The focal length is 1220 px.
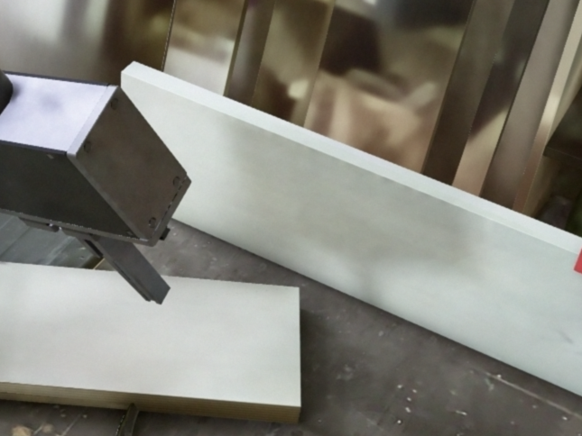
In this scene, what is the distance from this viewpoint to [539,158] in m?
1.894

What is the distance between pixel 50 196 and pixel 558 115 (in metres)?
1.373

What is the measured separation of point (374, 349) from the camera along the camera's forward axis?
0.933m

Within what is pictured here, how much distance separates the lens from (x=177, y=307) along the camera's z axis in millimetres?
911

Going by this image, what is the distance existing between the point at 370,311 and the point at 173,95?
0.749 feet

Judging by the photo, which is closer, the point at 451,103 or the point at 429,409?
the point at 429,409

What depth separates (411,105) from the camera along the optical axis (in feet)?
6.436

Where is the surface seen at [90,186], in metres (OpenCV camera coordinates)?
(-0.095, -0.015, 0.577)

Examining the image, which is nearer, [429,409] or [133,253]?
[133,253]

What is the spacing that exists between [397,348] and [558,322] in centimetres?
12.2

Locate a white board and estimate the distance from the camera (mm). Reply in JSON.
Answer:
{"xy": [37, 318], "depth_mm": 884}

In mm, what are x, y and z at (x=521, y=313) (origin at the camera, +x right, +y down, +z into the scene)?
(168, 71, 904)

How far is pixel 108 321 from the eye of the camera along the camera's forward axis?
0.891m

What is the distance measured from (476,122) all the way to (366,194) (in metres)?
1.076

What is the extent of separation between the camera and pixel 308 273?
0.980 meters

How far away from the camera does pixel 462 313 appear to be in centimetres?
92.9

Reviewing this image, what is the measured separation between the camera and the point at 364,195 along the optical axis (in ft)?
2.980
